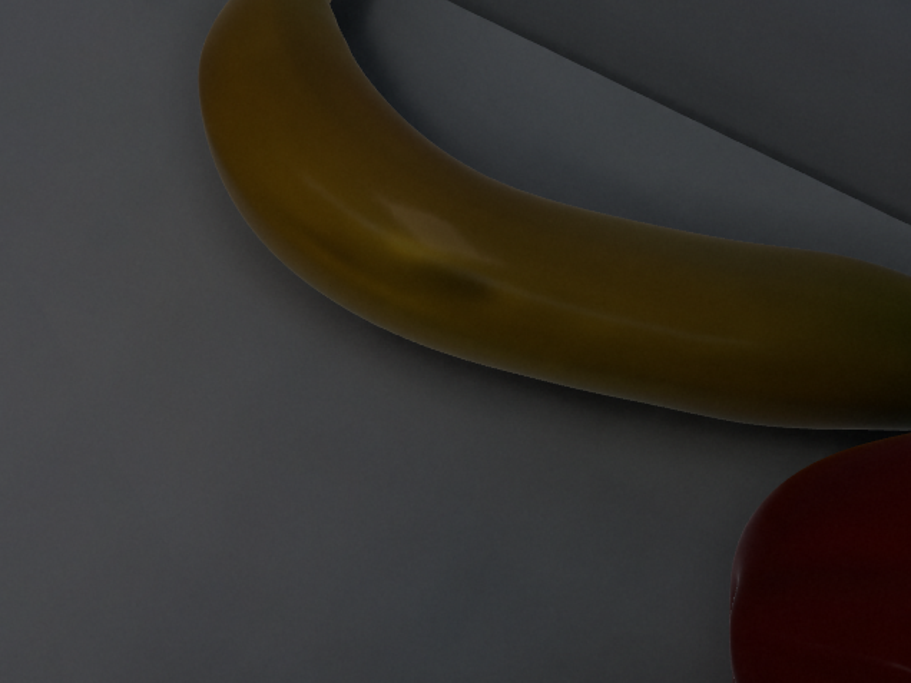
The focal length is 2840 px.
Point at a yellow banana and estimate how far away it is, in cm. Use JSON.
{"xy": [287, 79], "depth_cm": 57.0}
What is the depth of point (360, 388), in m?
0.572
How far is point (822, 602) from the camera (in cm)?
47.6
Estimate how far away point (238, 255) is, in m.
0.594
